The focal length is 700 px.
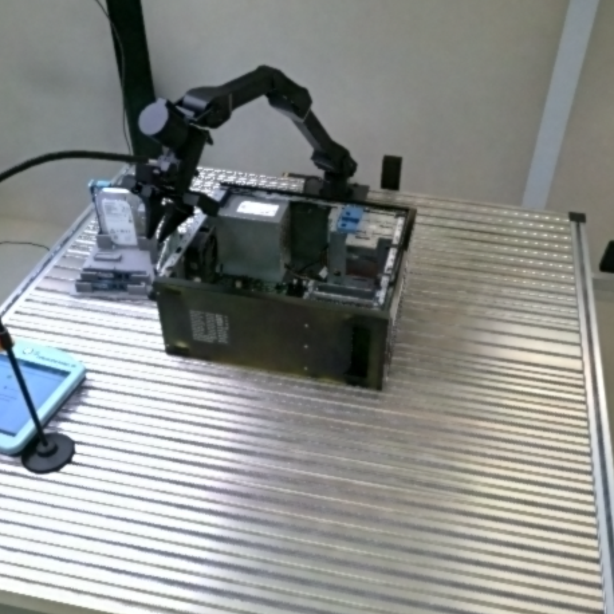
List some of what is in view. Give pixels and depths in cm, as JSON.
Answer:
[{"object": "open computer case", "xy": [260, 306], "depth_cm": 120.2}]

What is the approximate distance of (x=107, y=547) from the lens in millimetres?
1023

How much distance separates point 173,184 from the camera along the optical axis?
122.7 cm

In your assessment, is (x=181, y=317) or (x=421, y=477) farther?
(x=181, y=317)

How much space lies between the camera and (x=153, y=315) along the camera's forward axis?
1.43m

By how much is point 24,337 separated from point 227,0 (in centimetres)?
147.3

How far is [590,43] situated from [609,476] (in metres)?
1.56

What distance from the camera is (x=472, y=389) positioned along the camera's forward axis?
1.27m

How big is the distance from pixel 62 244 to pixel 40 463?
0.65 meters

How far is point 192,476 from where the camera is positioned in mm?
1120

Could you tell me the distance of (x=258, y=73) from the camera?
135.7 cm

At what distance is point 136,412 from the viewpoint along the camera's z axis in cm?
122.9

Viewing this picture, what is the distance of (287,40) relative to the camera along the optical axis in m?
2.39

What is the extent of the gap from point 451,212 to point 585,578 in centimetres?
98.2

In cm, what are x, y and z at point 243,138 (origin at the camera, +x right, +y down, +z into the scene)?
(-23.6, -62.8, 265.8)

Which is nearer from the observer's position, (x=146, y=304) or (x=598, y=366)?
(x=598, y=366)

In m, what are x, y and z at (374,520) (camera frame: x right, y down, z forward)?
(0.105, 0.331, 1.068)

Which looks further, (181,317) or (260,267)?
(260,267)
